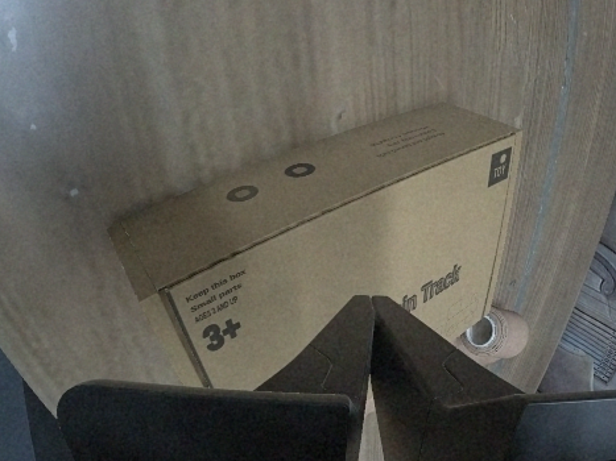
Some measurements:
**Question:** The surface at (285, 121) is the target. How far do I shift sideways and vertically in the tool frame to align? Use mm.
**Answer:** 34 millimetres left, 38 millimetres up

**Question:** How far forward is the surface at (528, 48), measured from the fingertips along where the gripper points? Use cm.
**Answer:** 23.9 centimetres

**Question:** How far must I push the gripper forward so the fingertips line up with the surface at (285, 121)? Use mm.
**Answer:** 122 millimetres

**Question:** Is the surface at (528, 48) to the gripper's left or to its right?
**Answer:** right

